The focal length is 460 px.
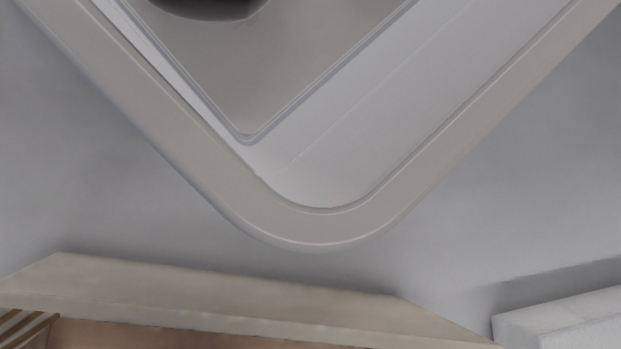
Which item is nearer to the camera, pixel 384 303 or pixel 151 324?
pixel 151 324

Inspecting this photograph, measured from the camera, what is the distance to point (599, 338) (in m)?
0.177

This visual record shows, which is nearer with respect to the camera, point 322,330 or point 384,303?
point 322,330

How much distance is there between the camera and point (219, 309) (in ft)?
0.365

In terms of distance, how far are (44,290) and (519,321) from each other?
17.0 cm

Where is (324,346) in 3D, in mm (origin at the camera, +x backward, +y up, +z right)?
(-175, -66, 5)

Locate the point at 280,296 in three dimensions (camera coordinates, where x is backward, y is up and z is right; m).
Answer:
(-0.140, -0.038, -0.009)

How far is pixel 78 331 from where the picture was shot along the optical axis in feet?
0.498

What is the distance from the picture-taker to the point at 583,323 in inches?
6.92

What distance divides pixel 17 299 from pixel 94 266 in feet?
0.136

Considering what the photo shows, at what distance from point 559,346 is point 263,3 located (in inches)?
6.43

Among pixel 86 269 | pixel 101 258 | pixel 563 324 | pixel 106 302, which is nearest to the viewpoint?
pixel 106 302

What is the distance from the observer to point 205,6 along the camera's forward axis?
139 millimetres

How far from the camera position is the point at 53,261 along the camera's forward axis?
0.438ft

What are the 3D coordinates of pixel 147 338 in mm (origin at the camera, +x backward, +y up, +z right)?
(-158, -57, -56)

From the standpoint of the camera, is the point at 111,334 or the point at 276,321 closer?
the point at 276,321

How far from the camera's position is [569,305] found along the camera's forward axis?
0.196 metres

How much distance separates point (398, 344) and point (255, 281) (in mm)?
59

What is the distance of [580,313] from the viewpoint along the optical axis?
18.6 cm

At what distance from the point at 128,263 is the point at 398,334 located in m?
0.090

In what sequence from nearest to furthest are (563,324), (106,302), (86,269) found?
(106,302) → (86,269) → (563,324)

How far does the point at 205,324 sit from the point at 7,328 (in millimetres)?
40

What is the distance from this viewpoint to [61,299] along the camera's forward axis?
0.098 meters
